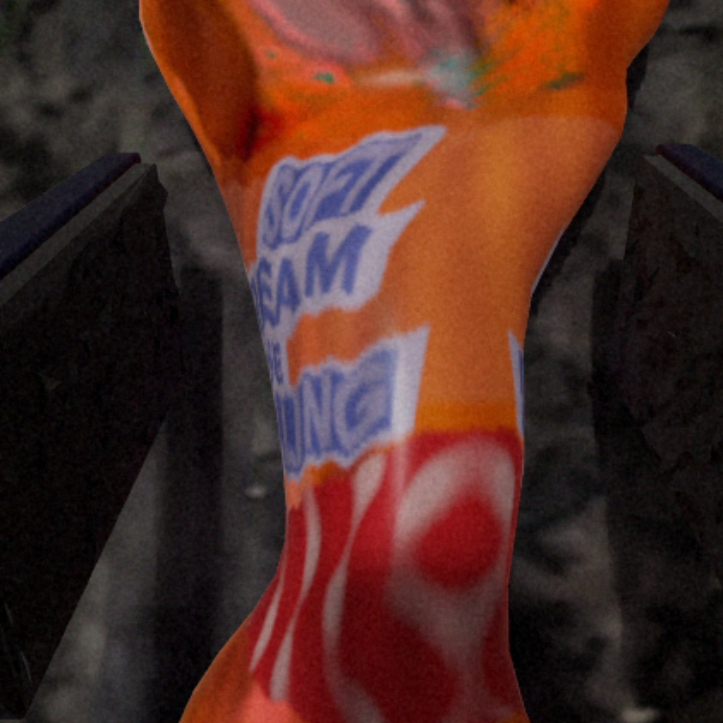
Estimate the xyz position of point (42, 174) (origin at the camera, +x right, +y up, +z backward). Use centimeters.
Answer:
(-4.7, 2.7, -11.5)

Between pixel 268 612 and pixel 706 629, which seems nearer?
pixel 268 612

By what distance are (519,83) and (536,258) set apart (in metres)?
0.020

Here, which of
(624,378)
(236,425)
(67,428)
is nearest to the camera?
(67,428)

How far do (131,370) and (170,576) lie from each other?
3.9 centimetres

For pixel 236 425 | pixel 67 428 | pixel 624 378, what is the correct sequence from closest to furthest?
pixel 67 428 → pixel 624 378 → pixel 236 425

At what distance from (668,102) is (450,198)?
0.176 feet

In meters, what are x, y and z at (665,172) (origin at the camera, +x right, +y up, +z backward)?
(0.029, 0.018, -0.076)

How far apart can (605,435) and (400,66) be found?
53 mm

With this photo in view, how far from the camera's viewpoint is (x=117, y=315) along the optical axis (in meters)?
0.070

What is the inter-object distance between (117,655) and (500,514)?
0.057m

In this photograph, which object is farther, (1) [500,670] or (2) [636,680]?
(2) [636,680]

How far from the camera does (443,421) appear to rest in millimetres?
70

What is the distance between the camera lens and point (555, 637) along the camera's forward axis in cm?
9.8

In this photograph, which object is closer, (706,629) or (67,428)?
(67,428)

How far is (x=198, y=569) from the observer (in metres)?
0.102

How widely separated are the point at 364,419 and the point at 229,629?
0.045 meters

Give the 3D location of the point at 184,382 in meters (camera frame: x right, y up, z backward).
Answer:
(-0.024, -0.003, -0.107)

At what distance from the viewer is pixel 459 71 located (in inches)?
3.39

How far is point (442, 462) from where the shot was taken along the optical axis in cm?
6.9

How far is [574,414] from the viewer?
10.4cm

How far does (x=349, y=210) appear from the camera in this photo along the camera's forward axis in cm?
7.8

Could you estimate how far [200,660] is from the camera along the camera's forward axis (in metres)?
0.099
